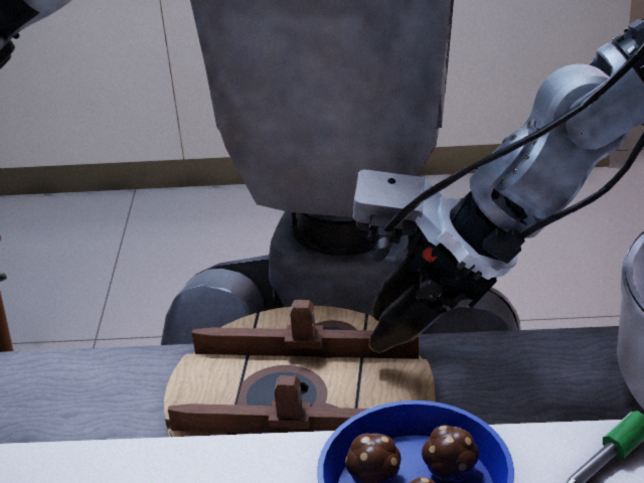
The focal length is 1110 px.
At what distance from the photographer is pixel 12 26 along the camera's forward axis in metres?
0.887

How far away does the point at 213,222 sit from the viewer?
7.802 feet

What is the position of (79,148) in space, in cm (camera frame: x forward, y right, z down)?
(239.6, -52.1, -20.1)

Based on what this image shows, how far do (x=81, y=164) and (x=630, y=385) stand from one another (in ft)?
6.158

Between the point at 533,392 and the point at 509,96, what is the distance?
1573mm

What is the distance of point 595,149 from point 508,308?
0.289 m

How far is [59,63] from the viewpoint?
228.3 cm

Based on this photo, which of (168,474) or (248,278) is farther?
(248,278)

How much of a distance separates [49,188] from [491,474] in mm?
2041

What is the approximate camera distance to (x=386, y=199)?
0.757 meters

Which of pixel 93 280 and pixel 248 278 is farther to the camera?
pixel 93 280

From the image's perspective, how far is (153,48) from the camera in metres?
2.262

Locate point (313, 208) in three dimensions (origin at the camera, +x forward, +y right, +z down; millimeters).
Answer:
(931, -7, -27)

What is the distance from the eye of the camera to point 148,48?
226.2cm

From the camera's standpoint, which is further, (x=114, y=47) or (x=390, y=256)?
(x=114, y=47)

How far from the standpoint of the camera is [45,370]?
87.3 cm

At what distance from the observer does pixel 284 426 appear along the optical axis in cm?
77.2
